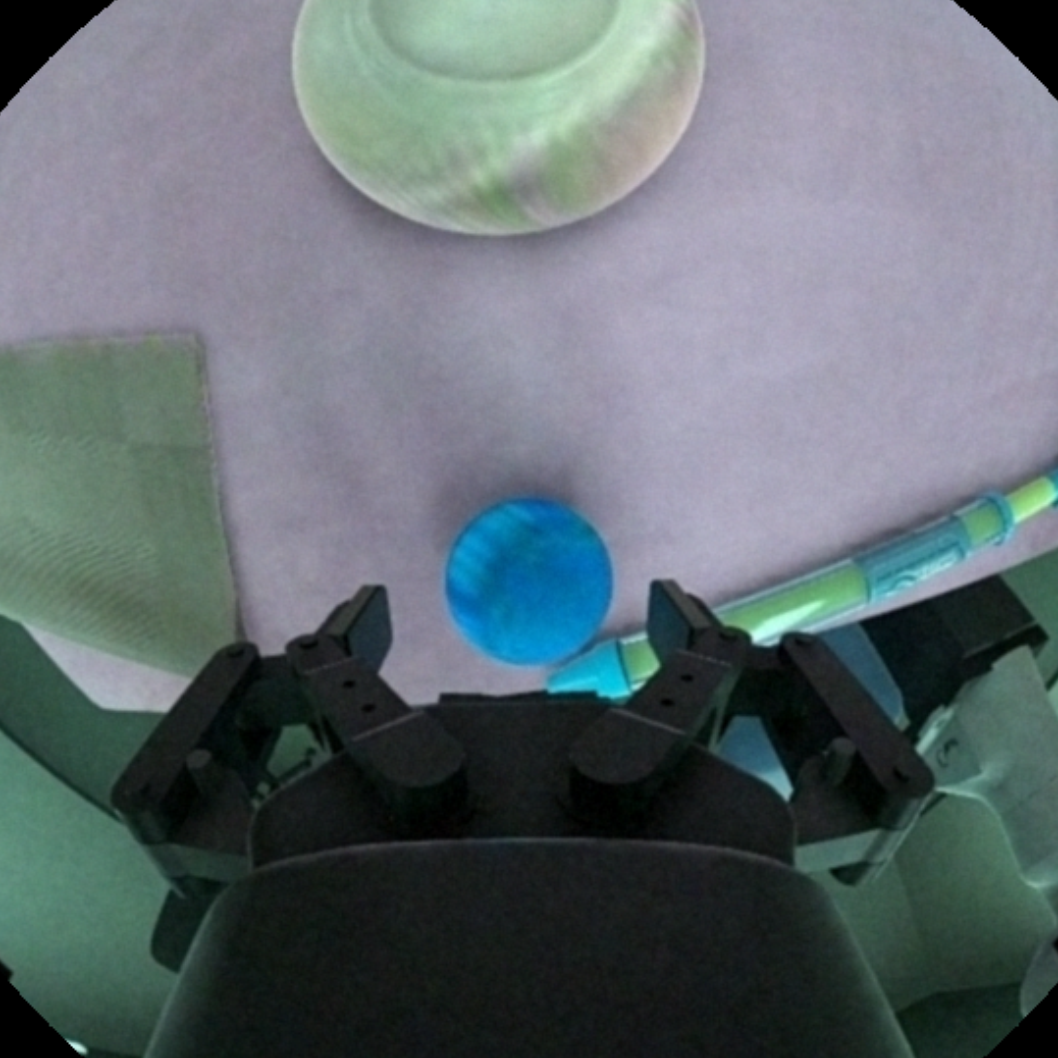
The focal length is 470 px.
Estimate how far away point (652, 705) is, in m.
0.073
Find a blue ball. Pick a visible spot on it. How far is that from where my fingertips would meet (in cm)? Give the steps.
Where the fingertips would meet: pixel (518, 604), depth ≈ 15.4 cm
Blue ball: pixel (527, 552), depth ≈ 15.1 cm
Forward = object depth - fingertip depth = 15.1 - 15.4 = -0.3 cm
Right of the fingertips ≈ 0.3 cm
Down from the fingertips ≈ -1.7 cm
Straight-line distance = sqrt(forward^2 + right^2 + down^2) = sqrt((-0.3)^2 + 0.3^2 + (-1.7)^2) = 1.8 cm
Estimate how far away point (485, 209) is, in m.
0.098
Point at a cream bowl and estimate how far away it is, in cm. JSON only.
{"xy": [448, 16], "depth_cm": 5.1}
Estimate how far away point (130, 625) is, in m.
0.213
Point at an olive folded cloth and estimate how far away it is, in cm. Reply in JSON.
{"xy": [89, 517], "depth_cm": 17.9}
